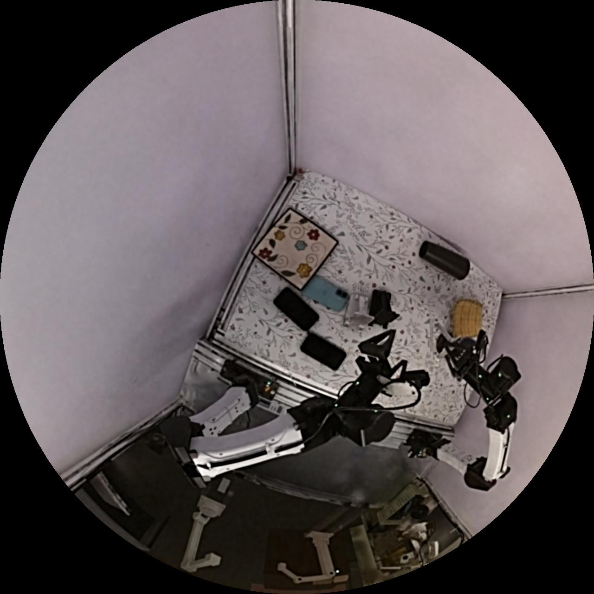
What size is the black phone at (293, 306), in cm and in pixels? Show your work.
Actual size ≈ 14.8 cm
Opposite edges: (279, 293), (313, 325)
Size in the image = √((313 − 279)² + (325 − 293)²) = 47 px
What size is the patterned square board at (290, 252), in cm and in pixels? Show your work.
Actual size ≈ 21.7 cm
Opposite edges: (275, 273), (314, 222)
Size in the image = √((314 − 275)² + (273 − 222)²) = 64 px
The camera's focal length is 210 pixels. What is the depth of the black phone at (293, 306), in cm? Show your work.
Depth = focal length × actual size ÷ size in the image = 210 × 14.8 ÷ 47 = 66.1 cm
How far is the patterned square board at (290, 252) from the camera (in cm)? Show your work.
Depth = focal length × actual size ÷ size in the image = 210 × 21.7 ÷ 64 = 71.2 cm
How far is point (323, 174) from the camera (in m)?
0.688
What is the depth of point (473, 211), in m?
0.447
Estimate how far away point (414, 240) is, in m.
0.678
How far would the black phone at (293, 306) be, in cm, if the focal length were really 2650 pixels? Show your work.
Depth = focal length × actual size ÷ size in the image = 2650 × 14.8 ÷ 47 = 834.5 cm
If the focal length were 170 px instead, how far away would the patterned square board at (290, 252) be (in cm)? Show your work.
Depth = focal length × actual size ÷ size in the image = 170 × 21.7 ÷ 64 = 57.6 cm
